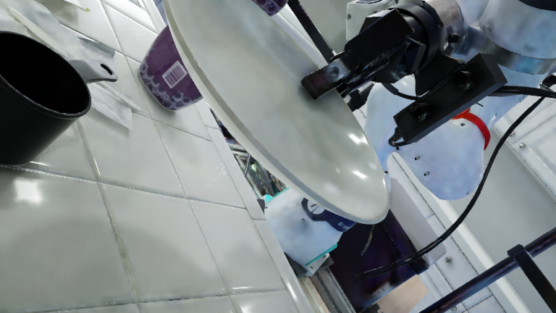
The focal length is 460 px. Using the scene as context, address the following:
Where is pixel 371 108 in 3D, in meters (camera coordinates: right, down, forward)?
(0.168, -0.087, 0.827)

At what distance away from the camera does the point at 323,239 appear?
34.10 inches

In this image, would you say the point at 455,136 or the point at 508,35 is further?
the point at 455,136

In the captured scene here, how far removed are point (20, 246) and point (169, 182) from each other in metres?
0.194

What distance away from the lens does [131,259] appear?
14.12 inches

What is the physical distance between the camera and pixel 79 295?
0.985ft

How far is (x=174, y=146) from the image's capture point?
53.1 centimetres

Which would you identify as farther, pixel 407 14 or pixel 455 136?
pixel 455 136

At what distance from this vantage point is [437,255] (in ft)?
3.850

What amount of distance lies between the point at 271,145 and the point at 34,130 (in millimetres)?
156

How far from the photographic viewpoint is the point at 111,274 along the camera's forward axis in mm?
332

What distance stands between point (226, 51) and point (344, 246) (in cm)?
84.5

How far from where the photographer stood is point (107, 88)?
0.484 m

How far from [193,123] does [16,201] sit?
32.1cm

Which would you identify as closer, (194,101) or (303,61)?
(303,61)

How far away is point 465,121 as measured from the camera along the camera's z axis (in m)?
0.796

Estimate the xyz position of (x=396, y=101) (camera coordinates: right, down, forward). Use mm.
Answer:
(205, -94, 792)
